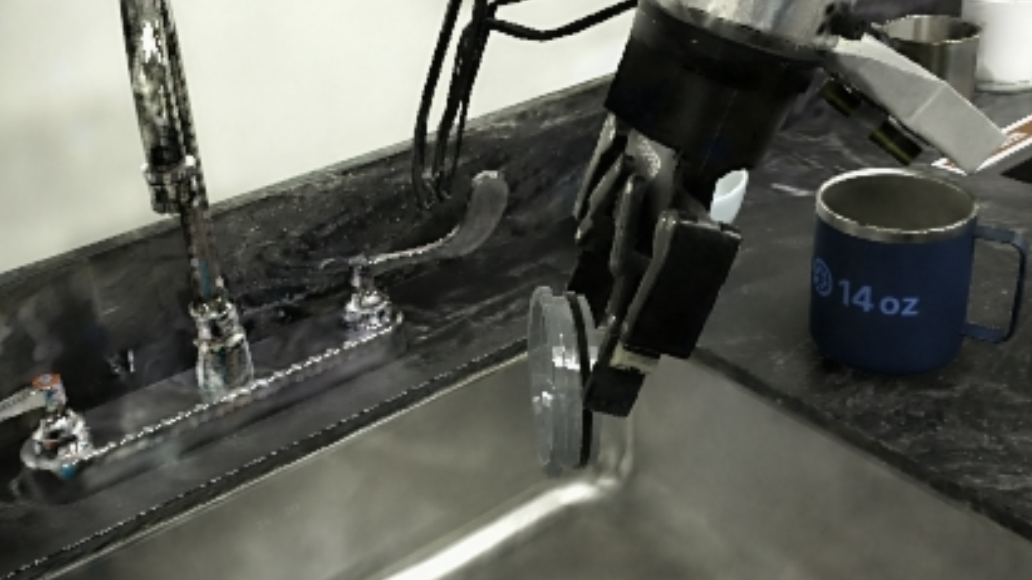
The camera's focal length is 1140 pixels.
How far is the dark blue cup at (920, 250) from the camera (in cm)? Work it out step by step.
Physical size ≈ 12.5 cm
Edges: (914, 376), (924, 173)
Size in the image = √((924 - 914)² + (376 - 173)²) = 203 px
Depth = focal length × physical size / size in the image = 1140 × 12.5 / 203 = 70.2 cm
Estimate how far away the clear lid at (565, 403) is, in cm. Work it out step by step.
Physical size ≈ 7.6 cm
Edges: (558, 296), (570, 466)
Size in the image = √((570 - 558)² + (466 - 296)²) = 170 px
Depth = focal length × physical size / size in the image = 1140 × 7.6 / 170 = 51.0 cm
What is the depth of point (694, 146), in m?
0.456
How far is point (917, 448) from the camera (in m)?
0.620
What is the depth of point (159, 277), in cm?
71.9
